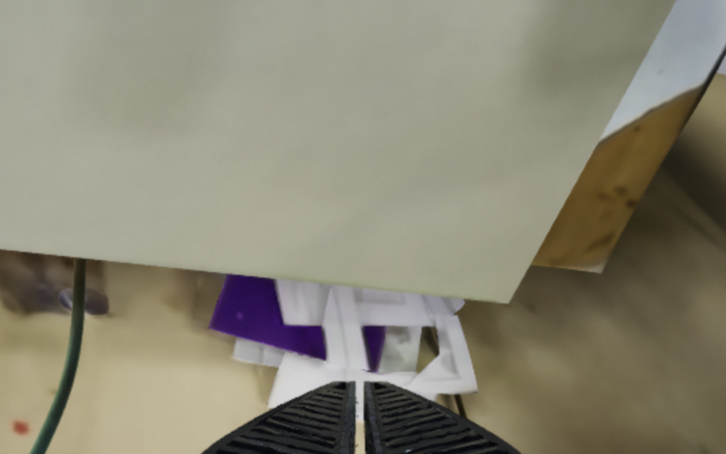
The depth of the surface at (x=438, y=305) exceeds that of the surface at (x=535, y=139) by 0.21 m.
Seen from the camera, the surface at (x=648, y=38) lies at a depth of 0.29 m.
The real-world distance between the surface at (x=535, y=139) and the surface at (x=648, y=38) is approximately 0.05 m.
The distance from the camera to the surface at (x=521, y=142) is 0.30 m.
